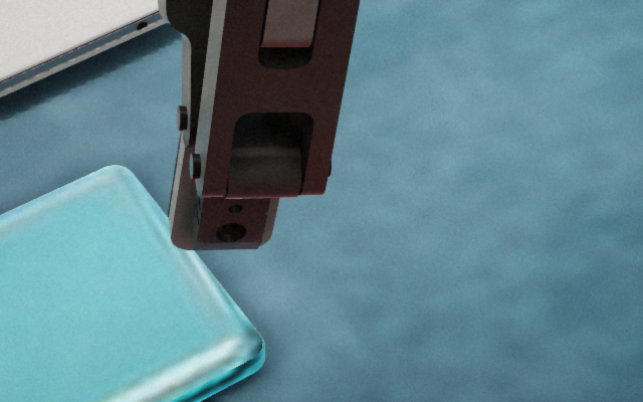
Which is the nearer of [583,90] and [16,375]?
[16,375]

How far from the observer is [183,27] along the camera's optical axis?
42.1cm

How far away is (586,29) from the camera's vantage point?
60.4 centimetres

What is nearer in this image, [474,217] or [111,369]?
[111,369]

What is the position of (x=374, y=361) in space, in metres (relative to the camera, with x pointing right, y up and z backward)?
(0.013, -0.040, -0.533)

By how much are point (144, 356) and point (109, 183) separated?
5.5 centimetres

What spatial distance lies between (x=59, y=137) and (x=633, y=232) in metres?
0.154

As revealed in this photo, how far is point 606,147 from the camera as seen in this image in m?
0.577

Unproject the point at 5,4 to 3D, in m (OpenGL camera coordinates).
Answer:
(-0.086, 0.053, -0.586)

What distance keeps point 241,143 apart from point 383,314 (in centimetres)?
13.9

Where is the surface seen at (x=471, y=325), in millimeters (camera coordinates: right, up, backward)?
(38, -31, -541)

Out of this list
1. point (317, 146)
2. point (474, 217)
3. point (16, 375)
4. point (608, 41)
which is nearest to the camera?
point (317, 146)

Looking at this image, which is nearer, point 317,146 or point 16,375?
point 317,146

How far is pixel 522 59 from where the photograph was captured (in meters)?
0.597

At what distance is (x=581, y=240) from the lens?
558 mm

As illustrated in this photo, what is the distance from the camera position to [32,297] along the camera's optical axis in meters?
0.534

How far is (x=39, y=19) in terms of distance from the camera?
58.4 centimetres

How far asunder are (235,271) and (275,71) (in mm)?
163

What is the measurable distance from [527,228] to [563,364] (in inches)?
1.68

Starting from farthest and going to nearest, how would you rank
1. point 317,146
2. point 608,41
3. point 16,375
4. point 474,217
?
point 608,41, point 474,217, point 16,375, point 317,146

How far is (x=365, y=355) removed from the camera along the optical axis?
534 mm

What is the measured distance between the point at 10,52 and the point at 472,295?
5.52 inches

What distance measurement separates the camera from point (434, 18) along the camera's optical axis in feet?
1.988
